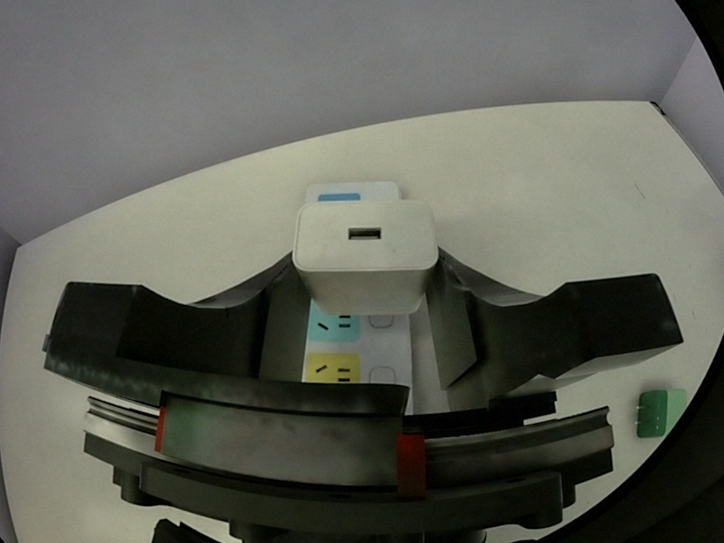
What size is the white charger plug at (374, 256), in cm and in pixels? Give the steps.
True span ≈ 5.4 cm
Endpoints: (292, 258), (438, 256)
Apparent span = sqrt((438 - 292)^2 + (258 - 256)^2) = 146 px
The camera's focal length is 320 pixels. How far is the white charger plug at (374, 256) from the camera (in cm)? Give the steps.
Depth = focal length * true span / apparent span = 320 * 5.4 / 146 = 11.8 cm
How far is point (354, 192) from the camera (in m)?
0.258
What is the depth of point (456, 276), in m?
0.100
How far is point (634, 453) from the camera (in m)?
0.163
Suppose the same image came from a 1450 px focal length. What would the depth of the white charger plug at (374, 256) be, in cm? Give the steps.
Depth = focal length * true span / apparent span = 1450 * 5.4 / 146 = 53.6 cm
